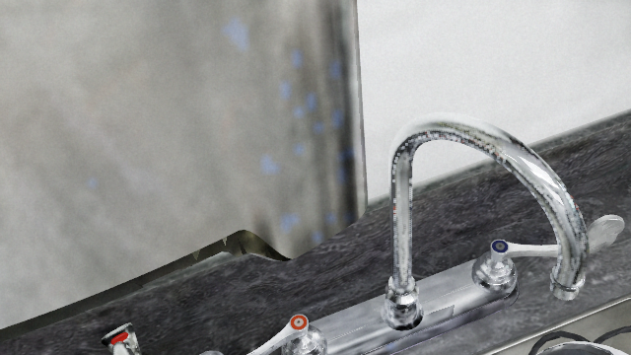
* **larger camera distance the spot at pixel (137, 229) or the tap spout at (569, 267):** The tap spout at (569, 267)
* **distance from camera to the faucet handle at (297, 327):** 57.2 centimetres
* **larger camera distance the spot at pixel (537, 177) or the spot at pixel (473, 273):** The spot at pixel (473, 273)
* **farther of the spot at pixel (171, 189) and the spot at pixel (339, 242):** The spot at pixel (339, 242)
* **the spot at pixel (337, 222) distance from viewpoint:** 30.2 centimetres
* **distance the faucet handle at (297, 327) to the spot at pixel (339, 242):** 9.5 centimetres
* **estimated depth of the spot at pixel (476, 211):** 66.7 centimetres
